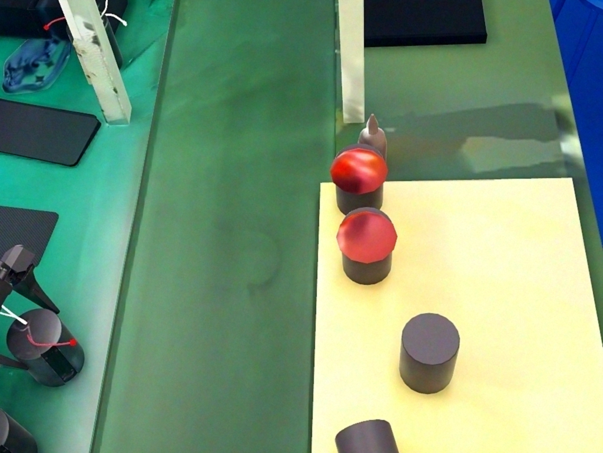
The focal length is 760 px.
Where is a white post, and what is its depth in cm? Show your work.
Position in the image: (103, 82)
Opposite edges: (81, 66), (113, 55)
Size in pixels = sqrt((113 - 81)^2 + (66 - 55)^2) = 34 px
Physical size: about 5.7 cm
Distance from the camera = focal length * physical size / size in pixels = 760 * 5.7 / 34 = 127.4 cm
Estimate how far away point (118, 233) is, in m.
1.219
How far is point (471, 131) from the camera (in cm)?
128.1
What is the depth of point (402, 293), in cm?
110.5
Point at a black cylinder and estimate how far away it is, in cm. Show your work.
Position in the image: (62, 354)
Opposite edges: (19, 315), (70, 379)
Size in pixels = sqrt((70 - 19)^2 + (379 - 315)^2) = 82 px
Physical size: about 11.9 cm
Distance from the camera = focal length * physical size / size in pixels = 760 * 11.9 / 82 = 110.3 cm
